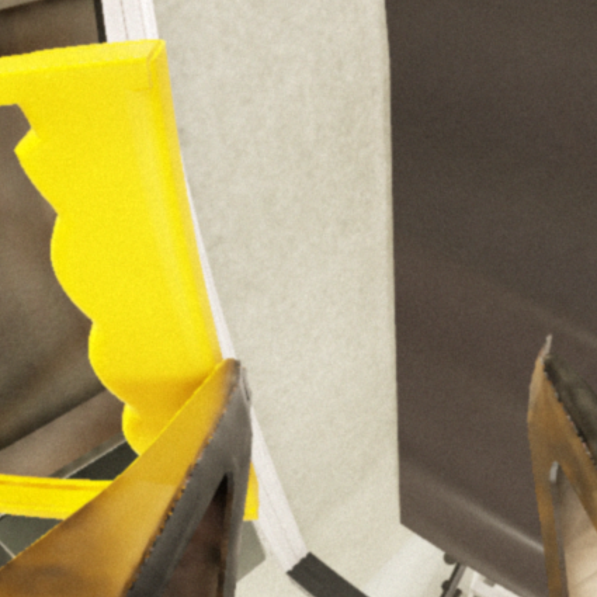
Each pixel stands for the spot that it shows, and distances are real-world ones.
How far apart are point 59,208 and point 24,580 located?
4.9cm

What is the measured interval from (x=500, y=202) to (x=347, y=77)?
0.715ft

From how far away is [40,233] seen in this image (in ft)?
0.438

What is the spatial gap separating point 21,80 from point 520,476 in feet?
3.048

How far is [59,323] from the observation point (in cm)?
14.9

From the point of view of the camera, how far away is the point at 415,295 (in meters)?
0.793

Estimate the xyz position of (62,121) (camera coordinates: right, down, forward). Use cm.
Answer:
(-3.1, -2.1, 6.9)

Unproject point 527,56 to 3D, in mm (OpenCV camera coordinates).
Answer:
(207, -216, 463)

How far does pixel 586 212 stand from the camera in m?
0.504

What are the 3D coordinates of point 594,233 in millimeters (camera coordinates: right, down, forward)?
(291, -54, 518)

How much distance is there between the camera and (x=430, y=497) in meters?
1.130

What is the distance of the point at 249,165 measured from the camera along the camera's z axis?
1.847 ft

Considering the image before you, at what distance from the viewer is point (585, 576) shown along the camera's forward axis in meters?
0.082

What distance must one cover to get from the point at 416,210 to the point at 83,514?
2.186ft

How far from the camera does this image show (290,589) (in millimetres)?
1106

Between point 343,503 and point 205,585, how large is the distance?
3.483 ft

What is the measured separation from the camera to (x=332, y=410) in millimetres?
895
